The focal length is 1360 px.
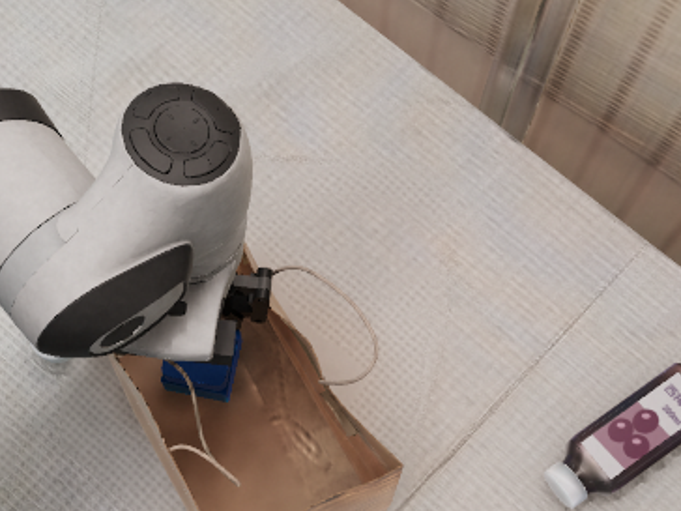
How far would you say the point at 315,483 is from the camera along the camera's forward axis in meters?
1.27

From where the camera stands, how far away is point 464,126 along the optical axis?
1387 millimetres

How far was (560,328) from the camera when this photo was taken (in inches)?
52.19

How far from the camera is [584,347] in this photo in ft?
4.33

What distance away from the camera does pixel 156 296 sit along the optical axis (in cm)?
80.3

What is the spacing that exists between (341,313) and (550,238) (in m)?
0.21

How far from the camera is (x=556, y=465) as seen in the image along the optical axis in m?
1.25

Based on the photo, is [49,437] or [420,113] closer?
[49,437]

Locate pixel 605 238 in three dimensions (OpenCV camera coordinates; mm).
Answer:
(252, -14, 1353)

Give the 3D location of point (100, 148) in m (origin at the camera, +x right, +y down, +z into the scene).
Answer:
(-0.242, -0.108, 1.375)

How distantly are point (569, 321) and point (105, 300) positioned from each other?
64.8 centimetres

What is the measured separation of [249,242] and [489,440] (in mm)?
300

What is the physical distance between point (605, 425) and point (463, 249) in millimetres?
221

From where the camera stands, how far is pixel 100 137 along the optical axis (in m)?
1.38

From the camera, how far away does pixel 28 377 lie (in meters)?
1.30
